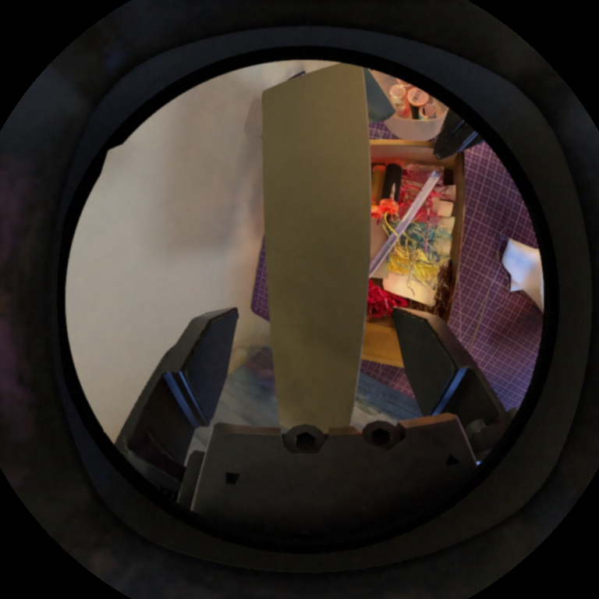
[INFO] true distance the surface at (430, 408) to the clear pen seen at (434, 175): 20.0 cm
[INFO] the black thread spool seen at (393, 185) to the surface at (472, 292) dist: 14.3 cm
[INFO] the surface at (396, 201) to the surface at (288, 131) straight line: 14.6 cm
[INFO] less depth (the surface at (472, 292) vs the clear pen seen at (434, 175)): the clear pen seen at (434, 175)
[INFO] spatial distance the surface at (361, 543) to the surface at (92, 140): 3.2 cm
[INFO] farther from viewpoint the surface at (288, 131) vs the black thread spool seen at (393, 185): the black thread spool seen at (393, 185)
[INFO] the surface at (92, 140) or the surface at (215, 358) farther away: the surface at (215, 358)
